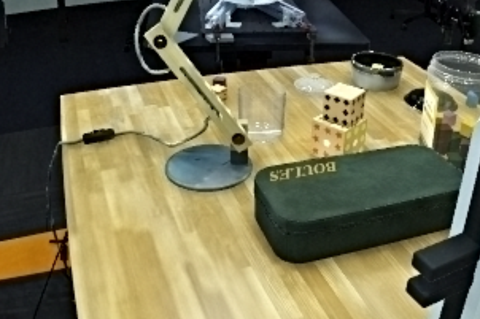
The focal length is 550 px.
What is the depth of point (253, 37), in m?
1.442
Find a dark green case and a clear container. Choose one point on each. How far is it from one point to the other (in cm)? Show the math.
Dark green case: pixel (294, 203), depth ≈ 72.4 cm
Clear container: pixel (266, 105), depth ≈ 96.4 cm
Gap across the image ≈ 16.6 cm
Depth gap = 96.4 - 72.4 = 24.0 cm
Straight-line distance = sqrt(gap across the image^2 + depth gap^2) = sqrt(16.6^2 + 24.0^2) = 29.2 cm
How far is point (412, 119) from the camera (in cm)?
115.2
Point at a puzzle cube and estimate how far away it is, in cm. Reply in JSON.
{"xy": [342, 96], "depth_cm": 91.7}
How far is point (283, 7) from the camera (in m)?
1.508
